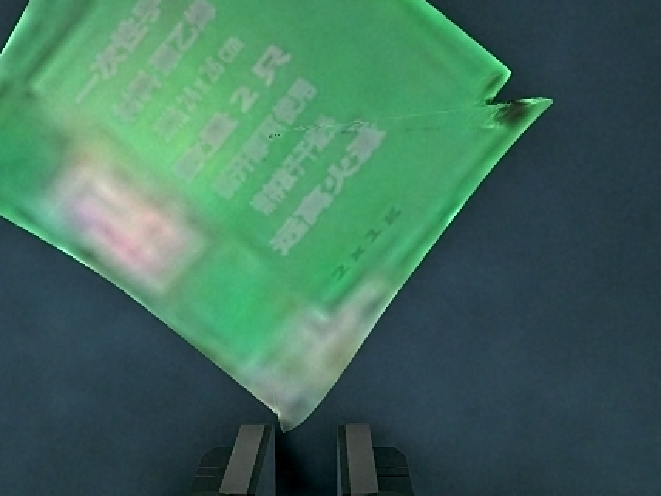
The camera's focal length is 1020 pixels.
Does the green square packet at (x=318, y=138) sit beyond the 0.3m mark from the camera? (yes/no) No.
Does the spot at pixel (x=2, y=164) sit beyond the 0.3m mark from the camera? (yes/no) No.
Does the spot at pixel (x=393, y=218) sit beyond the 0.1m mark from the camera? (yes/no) Yes.
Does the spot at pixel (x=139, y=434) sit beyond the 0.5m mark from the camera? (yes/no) No.
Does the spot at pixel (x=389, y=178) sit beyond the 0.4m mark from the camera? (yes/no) No.
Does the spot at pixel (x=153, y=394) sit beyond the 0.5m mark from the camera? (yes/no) No.
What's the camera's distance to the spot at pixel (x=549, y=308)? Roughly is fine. About 0.21m.
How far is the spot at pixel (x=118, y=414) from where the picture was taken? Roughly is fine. About 0.22m.
